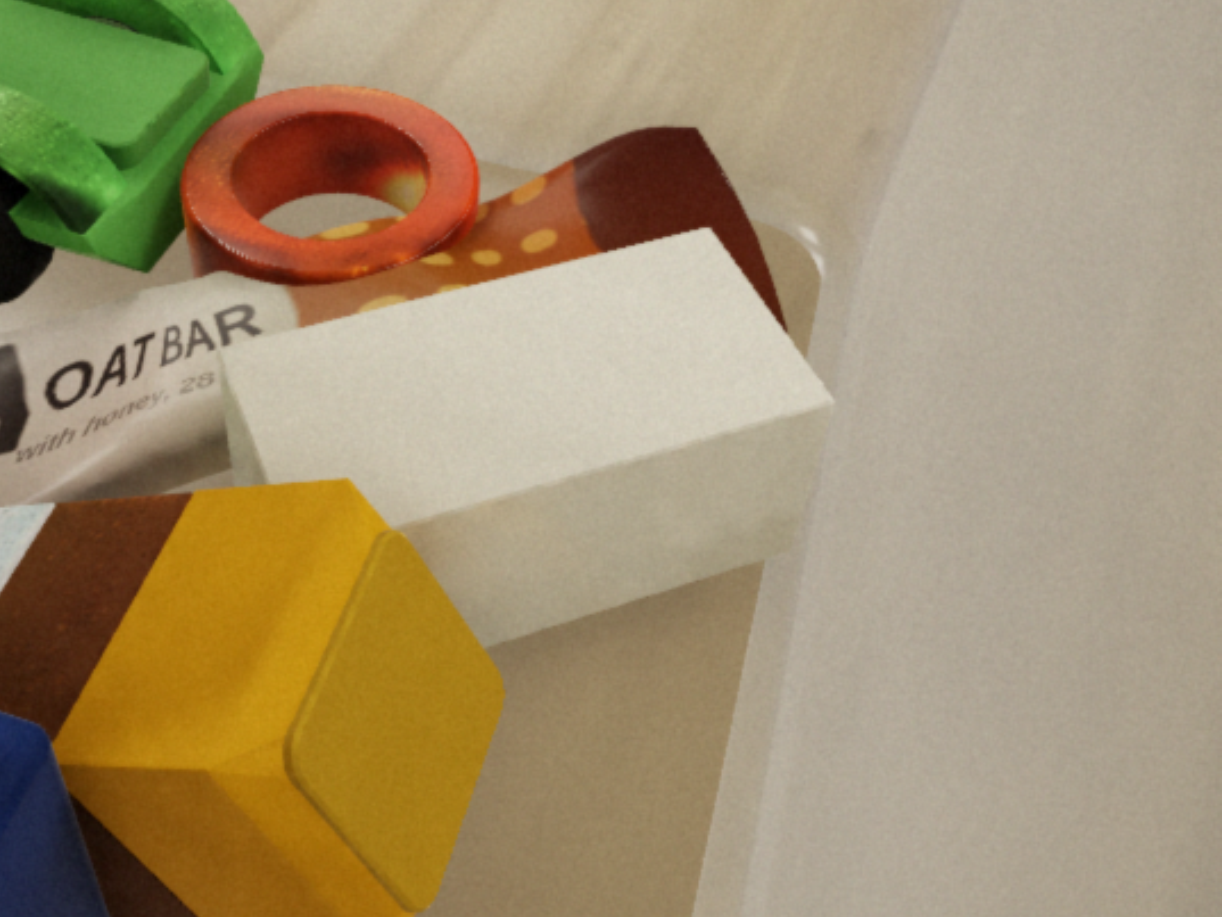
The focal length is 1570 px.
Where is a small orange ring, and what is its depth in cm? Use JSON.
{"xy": [260, 137], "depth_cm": 23.5}
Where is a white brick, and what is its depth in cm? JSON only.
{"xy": [469, 444], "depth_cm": 17.2}
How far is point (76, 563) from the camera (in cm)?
15.6
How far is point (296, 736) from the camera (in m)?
0.129
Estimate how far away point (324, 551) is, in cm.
14.1
